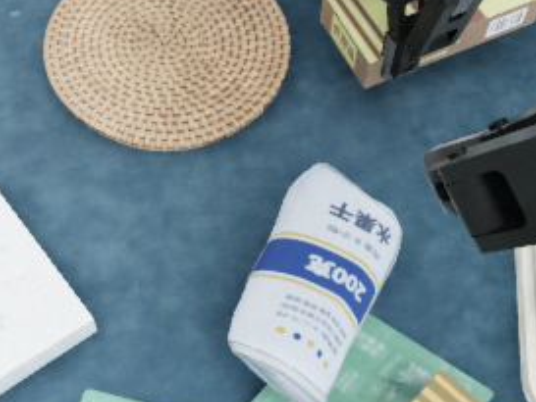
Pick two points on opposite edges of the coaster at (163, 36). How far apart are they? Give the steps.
Actual size ~ 15.7 cm
Edges: (43, 51), (290, 51)
Size in the image = 290 - 43 = 247 px
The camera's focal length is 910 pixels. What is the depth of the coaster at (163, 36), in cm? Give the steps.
Distance = focal length * actual size / size in the image = 910 * 15.7 / 247 = 57.8 cm
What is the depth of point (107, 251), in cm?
52.9
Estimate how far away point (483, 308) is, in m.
0.515
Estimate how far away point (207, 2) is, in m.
0.599
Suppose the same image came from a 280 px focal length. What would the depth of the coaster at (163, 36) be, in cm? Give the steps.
Distance = focal length * actual size / size in the image = 280 * 15.7 / 247 = 17.8 cm
